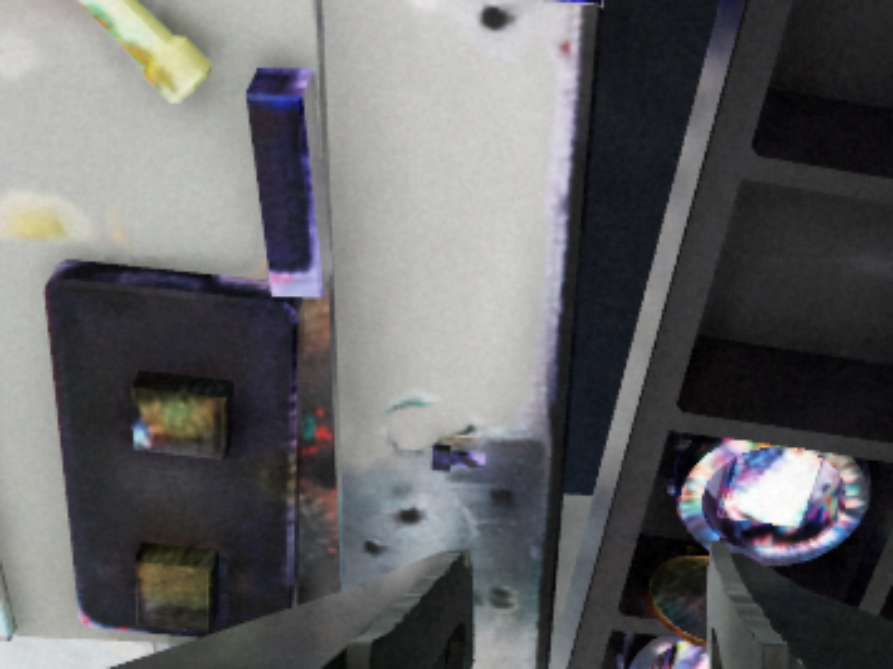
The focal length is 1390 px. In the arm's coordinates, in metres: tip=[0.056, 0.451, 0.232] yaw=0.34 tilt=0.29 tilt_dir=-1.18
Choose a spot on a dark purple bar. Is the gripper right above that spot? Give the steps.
Dark purple bar: pixel (300, 250)
Spot straight below the gripper: (602, 9)
Gap right in the picture ≈ -0.072 m
Gap up in the picture ≈ -0.037 m
Picture right, in the arm's axes = (cos(yaw), sin(yaw)) = (cos(0.34), sin(0.34)) = (0.943, 0.333)
Picture up, in the arm's axes = (-sin(yaw), cos(yaw)) = (-0.333, 0.943)
Move = gap right * picture right + gap up * picture up = -0.072 * (0.943, 0.333) + (-0.037) * (-0.333, 0.943) = (-0.056, -0.059) m
New position = tip + move = (0.056, 0.451) + (-0.056, -0.059) = (0.000, 0.392) m
Length of the move = sqrt((-0.056)^2 + (-0.059)^2) = 0.081 m
Lined up (within 0.02 m)? 0.081 >= 0.02, so no
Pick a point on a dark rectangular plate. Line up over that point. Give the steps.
Dark rectangular plate: pixel (164, 549)
Spot straight below the gripper: (602, 9)
Gap right in the picture ≈ -0.126 m
Gap up in the picture ≈ -0.142 m
Picture right, in the arm's axes = (cos(yaw), sin(yaw)) = (cos(0.34), sin(0.34)) = (0.943, 0.333)
Picture up, in the arm's axes = (-sin(yaw), cos(yaw)) = (-0.333, 0.943)
Move = gap right * picture right + gap up * picture up = -0.126 * (0.943, 0.333) + (-0.142) * (-0.333, 0.943) = (-0.072, -0.176) m
New position = tip + move = (0.056, 0.451) + (-0.072, -0.176) = (-0.016, 0.275) m
Length of the move = sqrt((-0.072)^2 + (-0.176)^2) = 0.190 m
Lined up before the move (within 0.02 m)? 0.190 >= 0.02, so no
